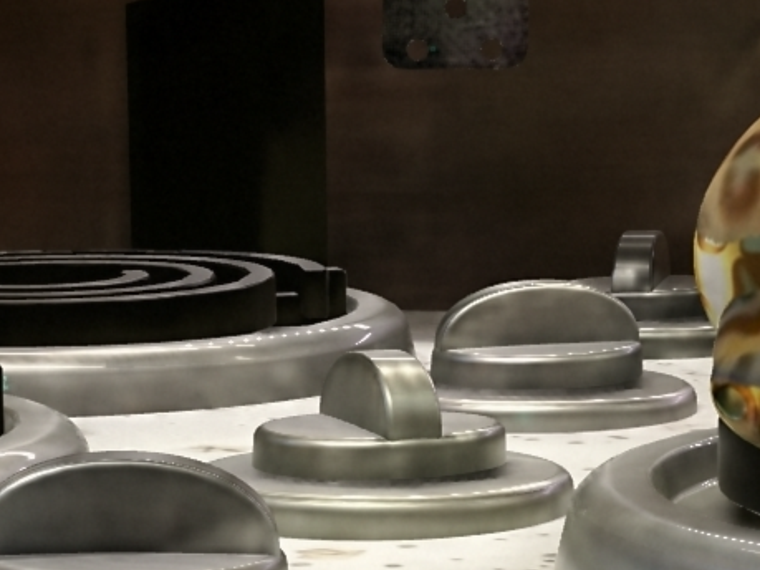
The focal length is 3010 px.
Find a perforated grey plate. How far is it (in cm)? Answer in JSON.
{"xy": [403, 28], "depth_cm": 57.4}
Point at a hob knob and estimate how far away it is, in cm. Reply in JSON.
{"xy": [45, 567], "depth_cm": 31.1}
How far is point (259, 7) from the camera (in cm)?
65.3
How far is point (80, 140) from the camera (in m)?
0.672
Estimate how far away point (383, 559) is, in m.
0.374
